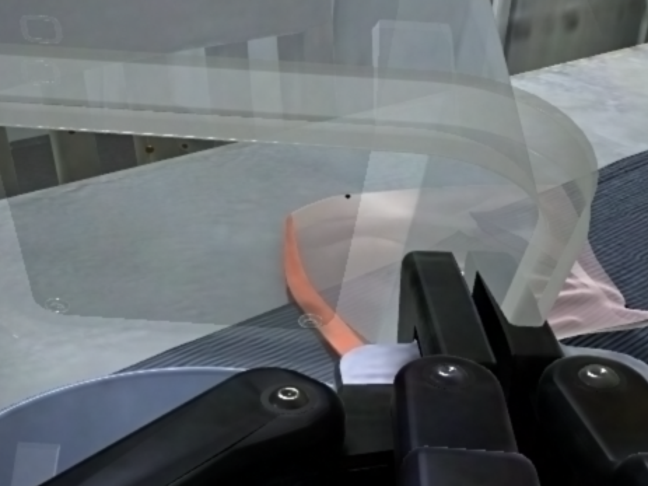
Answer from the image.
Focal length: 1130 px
Camera distance of the surface at (x=386, y=405)? Use inches.
=> 5.1in.
Give me the depth of the surface at (x=640, y=350). Use inches.
=> 18.9in.
Of the surface at (x=603, y=408) and the surface at (x=358, y=352), which has the smaller depth?
=> The surface at (x=603, y=408).
From the camera, how far is the surface at (x=634, y=217)? Use inches.
=> 23.9in.
Is distance camera to the surface at (x=556, y=359) smaller than 12in? Reply YES or NO.
=> YES.
what is distance between the surface at (x=634, y=217) and the surface at (x=640, y=350)
Use inches.
=> 5.6in.
Distance of the surface at (x=321, y=454) from the lens? Use inches.
=> 4.6in.
